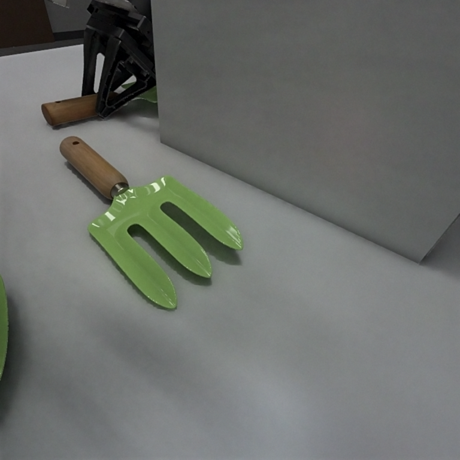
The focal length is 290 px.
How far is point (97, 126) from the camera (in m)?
0.320
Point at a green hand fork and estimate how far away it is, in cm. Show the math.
Location: (112, 232)
Edge pixels: (98, 241), (172, 177)
Size in pixels = √((172 - 98)² + (241 - 177)²) = 98 px
Physical size ≈ 7.2 cm
Depth = focal length · physical size / size in pixels = 290 · 7.2 / 98 = 21.3 cm
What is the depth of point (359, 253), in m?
0.215
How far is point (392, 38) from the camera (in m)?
0.155
